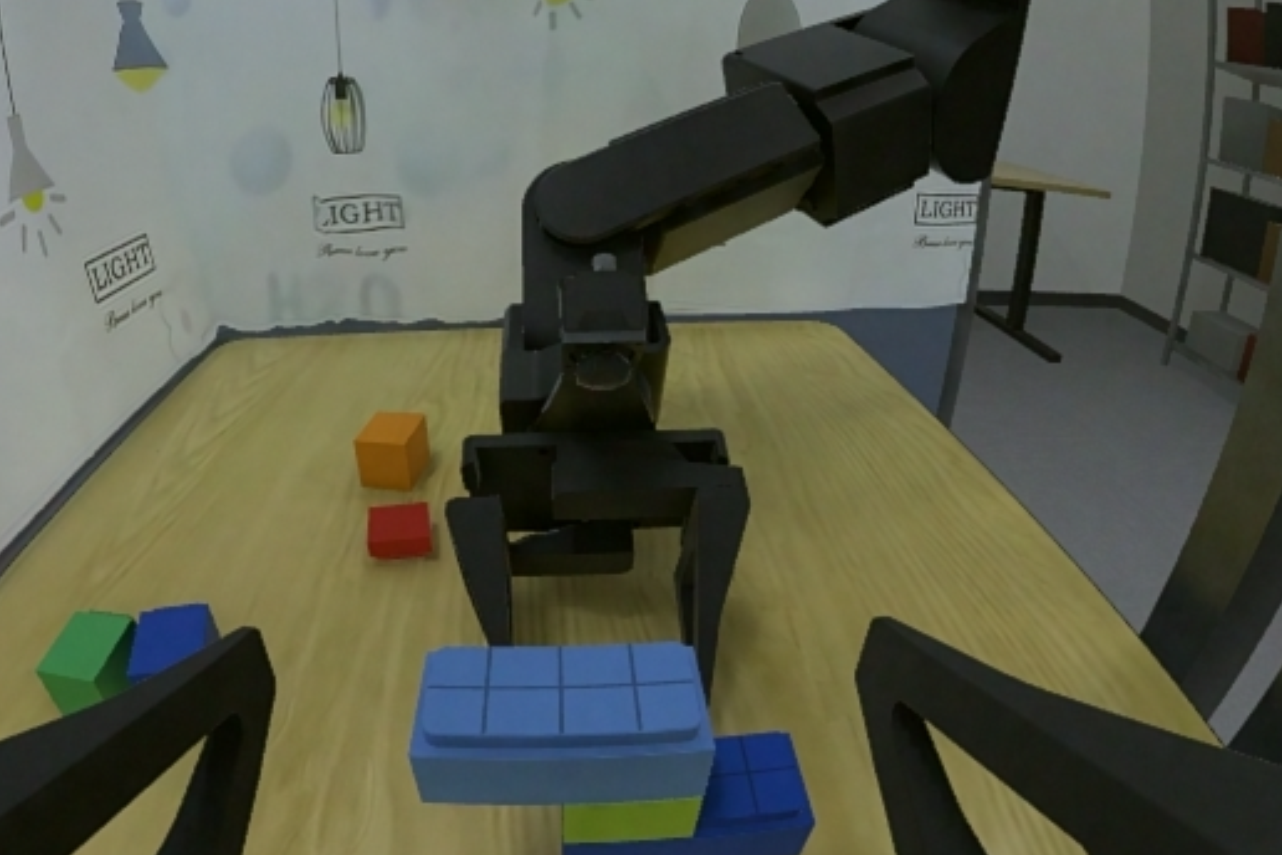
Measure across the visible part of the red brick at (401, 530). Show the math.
True size ≈ 3.1 cm
Edge pixels: (368, 530), (429, 530)
Apparent size = 429 - 368 = 61 px
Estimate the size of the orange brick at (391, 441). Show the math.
True size ≈ 4.7 cm
Edge pixels: (389, 489), (393, 412)
Apparent size = √((393 - 389)² + (489 - 412)²) = 77 px
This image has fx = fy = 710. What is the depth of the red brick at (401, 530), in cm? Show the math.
Depth = focal length · true size / apparent size = 710 · 3.1 / 61 = 36.1 cm
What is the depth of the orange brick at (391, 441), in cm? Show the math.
Depth = focal length · true size / apparent size = 710 · 4.7 / 77 = 43.3 cm
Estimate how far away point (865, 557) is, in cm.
32.6
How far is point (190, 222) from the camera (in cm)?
58.4
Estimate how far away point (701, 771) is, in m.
0.133
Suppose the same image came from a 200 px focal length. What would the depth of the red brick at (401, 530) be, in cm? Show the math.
Depth = focal length · true size / apparent size = 200 · 3.1 / 61 = 10.2 cm
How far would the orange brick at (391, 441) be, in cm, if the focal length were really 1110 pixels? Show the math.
Depth = focal length · true size / apparent size = 1110 · 4.7 / 77 = 67.8 cm
